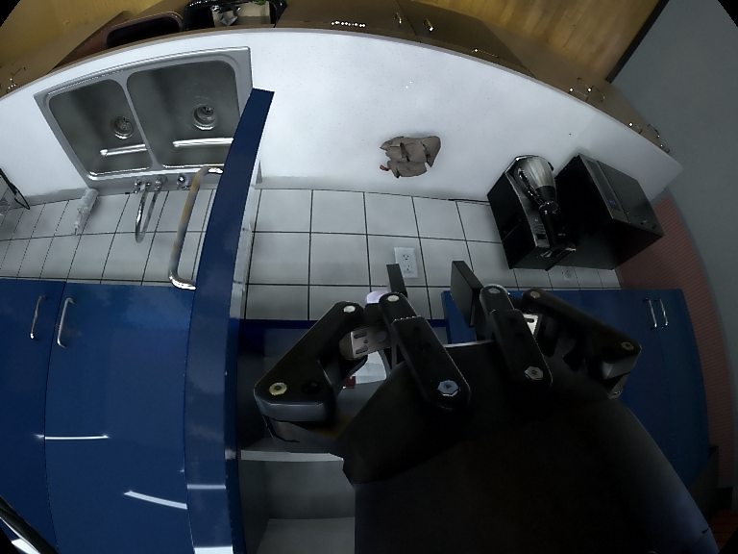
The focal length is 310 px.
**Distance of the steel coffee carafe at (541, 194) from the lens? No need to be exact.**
Approximately 96 cm.

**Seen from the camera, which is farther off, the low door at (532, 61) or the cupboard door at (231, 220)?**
That would be the low door.

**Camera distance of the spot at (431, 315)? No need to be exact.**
Depth: 101 cm.

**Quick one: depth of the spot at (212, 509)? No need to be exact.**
That's 9 cm.

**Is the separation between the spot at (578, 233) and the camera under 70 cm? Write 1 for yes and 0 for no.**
0

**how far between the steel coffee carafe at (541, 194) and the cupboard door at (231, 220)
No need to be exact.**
Roughly 110 cm in a straight line.

